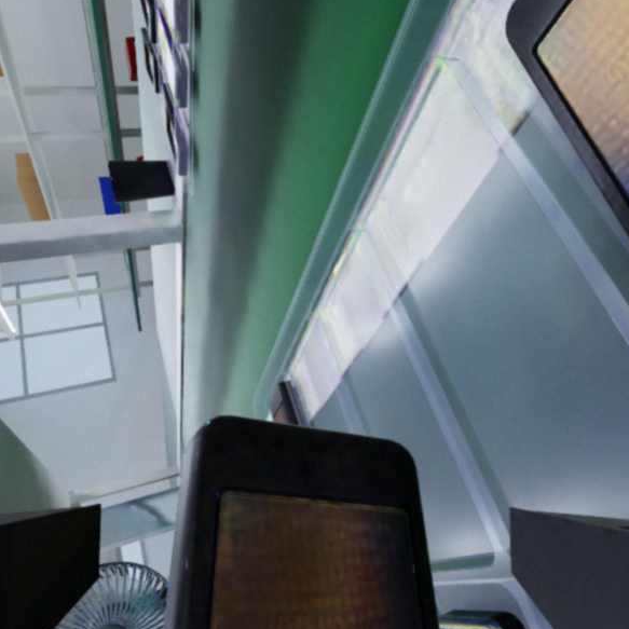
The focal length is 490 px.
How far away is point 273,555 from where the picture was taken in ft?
0.30

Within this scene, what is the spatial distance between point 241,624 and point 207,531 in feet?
0.05

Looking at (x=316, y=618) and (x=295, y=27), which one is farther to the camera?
(x=295, y=27)

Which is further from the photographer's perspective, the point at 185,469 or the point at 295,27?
the point at 295,27

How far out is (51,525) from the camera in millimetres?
65

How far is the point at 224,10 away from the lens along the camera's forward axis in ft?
1.44

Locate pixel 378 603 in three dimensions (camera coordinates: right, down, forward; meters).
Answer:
(0.013, 0.057, 0.095)

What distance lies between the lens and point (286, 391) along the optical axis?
0.40m

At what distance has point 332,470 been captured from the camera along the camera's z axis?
4.18 inches

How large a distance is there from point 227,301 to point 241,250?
13.3 cm

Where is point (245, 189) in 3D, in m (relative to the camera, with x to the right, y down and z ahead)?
(-0.067, -0.122, 0.476)

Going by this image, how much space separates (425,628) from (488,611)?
5.04 inches

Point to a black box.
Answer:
(137,176)

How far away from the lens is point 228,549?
0.289ft

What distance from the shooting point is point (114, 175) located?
31.66 inches

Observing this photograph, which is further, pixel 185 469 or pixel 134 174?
pixel 134 174

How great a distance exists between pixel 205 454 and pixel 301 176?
10.83 inches

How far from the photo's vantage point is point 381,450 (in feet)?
0.38
